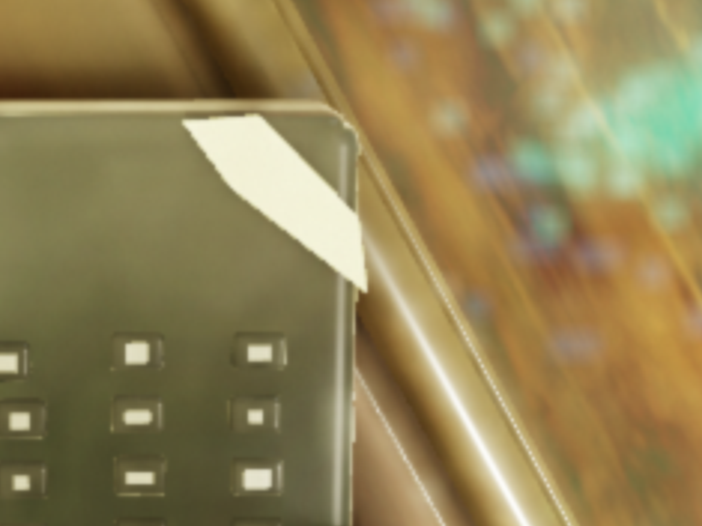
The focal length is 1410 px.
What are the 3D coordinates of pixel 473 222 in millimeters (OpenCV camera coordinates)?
(17, -6, 208)

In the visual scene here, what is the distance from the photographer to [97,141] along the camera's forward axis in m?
0.158

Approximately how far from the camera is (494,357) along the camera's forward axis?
0.672 ft

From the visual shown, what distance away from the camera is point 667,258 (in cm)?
24.3

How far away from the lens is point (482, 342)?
0.204 meters

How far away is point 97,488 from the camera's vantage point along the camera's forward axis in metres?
0.167

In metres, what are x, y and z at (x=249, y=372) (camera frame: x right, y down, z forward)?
(-0.012, 0.013, 0.167)

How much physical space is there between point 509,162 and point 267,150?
6.5 centimetres

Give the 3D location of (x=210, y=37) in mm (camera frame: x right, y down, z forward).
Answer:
(-19, -30, 186)

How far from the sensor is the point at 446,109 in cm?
20.8

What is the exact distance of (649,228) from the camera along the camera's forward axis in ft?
0.792

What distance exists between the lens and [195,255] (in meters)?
0.163

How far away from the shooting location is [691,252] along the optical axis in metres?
0.249
